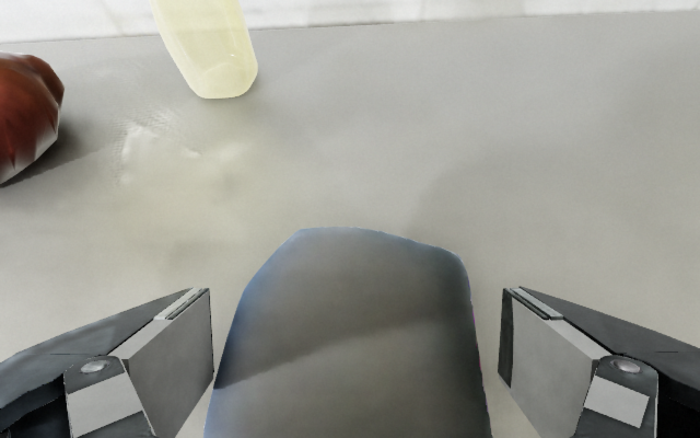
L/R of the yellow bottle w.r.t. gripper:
Left
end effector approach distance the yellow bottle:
8.9 centimetres
